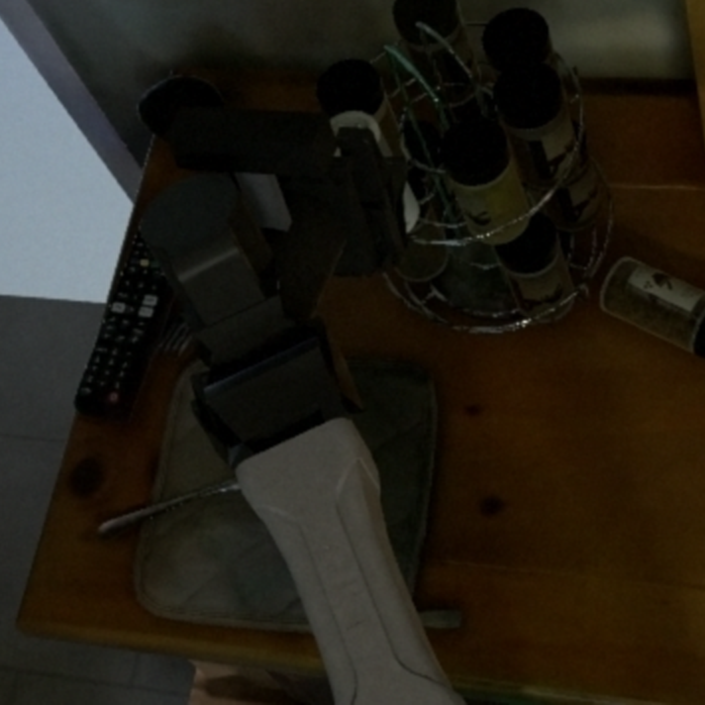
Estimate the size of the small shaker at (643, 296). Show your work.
True size ~ 7.6 cm
Edges: (605, 278), (700, 323)
Apparent size = sqrt((700 - 605)**2 + (323 - 278)**2) = 105 px
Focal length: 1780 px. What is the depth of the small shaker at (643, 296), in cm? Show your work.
Depth = focal length * true size / apparent size = 1780 * 7.6 / 105 = 128.8 cm
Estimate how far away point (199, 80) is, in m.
1.449
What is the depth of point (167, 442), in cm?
133.9
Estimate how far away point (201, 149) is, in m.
0.984
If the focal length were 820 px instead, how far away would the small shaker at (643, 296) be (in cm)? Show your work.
Depth = focal length * true size / apparent size = 820 * 7.6 / 105 = 59.4 cm
